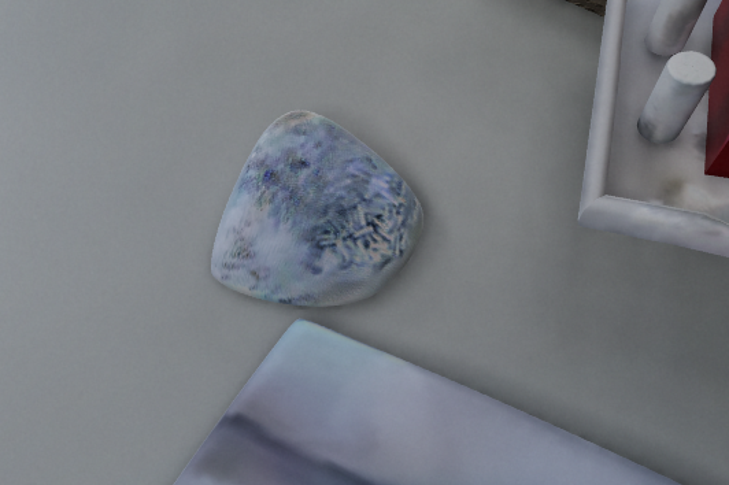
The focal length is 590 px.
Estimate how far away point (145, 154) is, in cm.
73.1
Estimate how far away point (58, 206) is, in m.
0.702
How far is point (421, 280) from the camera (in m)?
0.629
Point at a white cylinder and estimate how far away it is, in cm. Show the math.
Position in the image: (692, 80)
Edges: (648, 141), (700, 53)
Span in the image = √((700 - 648)² + (141 - 53)²) = 102 px
Physical span ≈ 8.2 cm
Depth = focal length · physical span / span in the image = 590 · 8.2 / 102 = 47.4 cm
